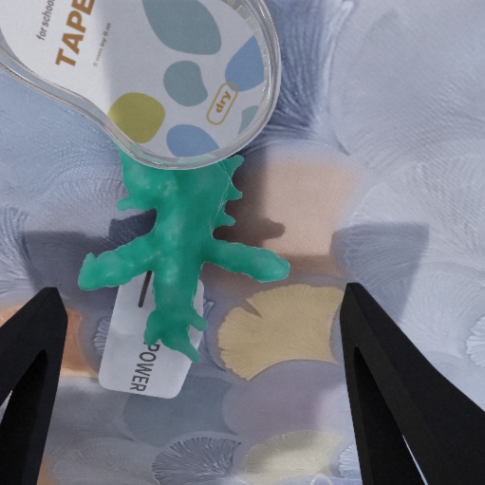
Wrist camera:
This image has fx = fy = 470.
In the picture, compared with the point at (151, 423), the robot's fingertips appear higher.
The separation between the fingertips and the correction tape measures 6.9cm.
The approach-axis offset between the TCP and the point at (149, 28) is 1.4cm.
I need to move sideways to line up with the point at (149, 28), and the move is 0.8cm left.
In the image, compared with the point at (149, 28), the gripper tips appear lower.
